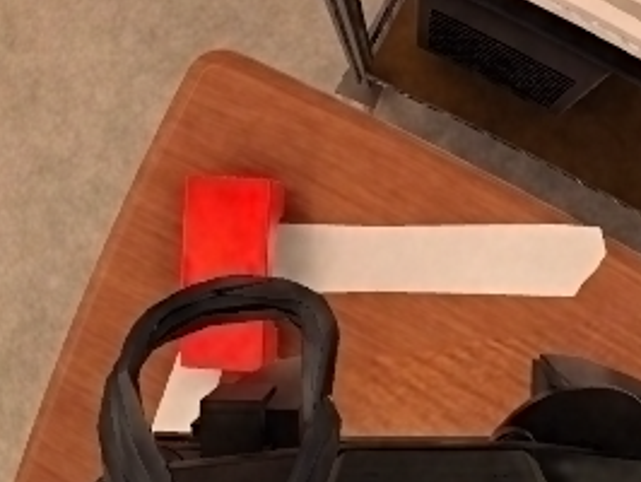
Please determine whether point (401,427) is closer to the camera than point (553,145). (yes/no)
yes
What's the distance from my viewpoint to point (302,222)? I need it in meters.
~0.265 meters
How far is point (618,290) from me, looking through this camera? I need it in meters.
~0.252 meters
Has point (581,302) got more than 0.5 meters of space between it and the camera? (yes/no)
no
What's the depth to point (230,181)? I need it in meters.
~0.240 meters
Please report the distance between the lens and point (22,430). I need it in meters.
~0.983 meters
